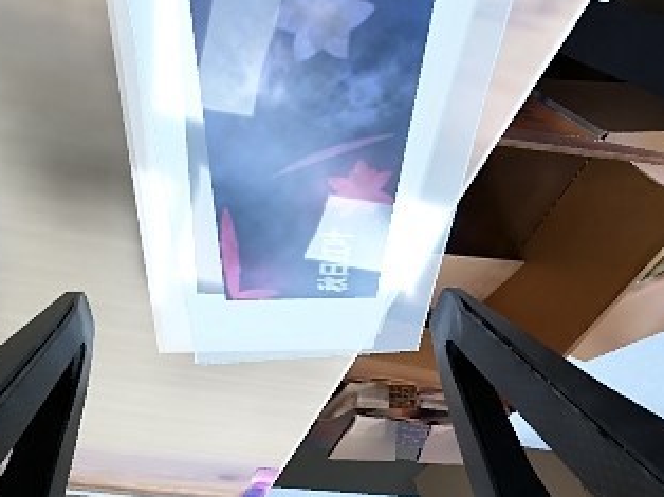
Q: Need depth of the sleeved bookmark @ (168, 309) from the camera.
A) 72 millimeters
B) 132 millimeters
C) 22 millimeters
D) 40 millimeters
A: B)
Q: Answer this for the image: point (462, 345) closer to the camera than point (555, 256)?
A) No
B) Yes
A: B)
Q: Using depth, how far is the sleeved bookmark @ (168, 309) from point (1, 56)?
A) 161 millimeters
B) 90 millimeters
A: B)
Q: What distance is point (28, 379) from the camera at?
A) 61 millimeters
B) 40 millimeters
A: A)
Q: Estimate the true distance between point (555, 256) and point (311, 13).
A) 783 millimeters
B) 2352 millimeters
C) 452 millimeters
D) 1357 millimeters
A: A)
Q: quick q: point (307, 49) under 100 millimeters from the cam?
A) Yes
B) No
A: A)
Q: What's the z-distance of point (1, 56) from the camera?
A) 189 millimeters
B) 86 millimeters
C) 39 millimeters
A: B)
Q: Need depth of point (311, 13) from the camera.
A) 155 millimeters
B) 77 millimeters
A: B)
